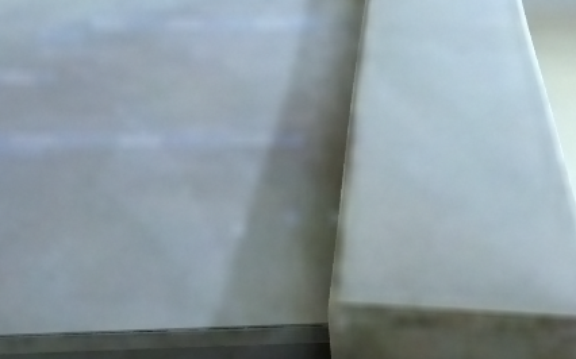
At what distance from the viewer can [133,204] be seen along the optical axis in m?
0.23

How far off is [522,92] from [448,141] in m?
0.04

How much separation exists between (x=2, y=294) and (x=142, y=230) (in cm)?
2.8

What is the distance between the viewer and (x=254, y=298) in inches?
7.86

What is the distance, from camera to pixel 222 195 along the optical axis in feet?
0.77

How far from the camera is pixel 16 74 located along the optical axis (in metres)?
0.30

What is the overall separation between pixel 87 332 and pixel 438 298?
0.05 m

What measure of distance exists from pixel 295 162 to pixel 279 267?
1.65 inches

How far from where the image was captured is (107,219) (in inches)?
9.01

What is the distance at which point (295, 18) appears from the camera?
0.34 m

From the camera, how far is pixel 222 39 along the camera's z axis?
12.61 inches

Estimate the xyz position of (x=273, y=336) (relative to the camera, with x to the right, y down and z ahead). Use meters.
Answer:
(-0.002, 0.024, 0.192)

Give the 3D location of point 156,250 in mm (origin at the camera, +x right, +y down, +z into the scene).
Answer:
(-22, 12, 217)

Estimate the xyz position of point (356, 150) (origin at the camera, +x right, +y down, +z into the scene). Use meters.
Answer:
(0.013, -0.005, 0.230)

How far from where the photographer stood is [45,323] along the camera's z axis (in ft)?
0.65

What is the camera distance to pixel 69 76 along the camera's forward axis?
11.76 inches
